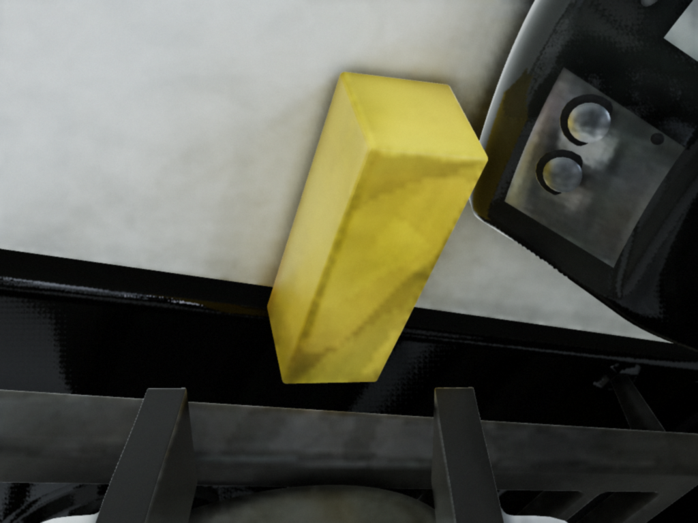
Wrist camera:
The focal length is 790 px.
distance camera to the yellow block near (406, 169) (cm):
15.8
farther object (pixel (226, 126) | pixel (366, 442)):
pixel (366, 442)
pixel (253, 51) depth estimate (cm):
16.2
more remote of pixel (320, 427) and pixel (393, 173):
pixel (320, 427)
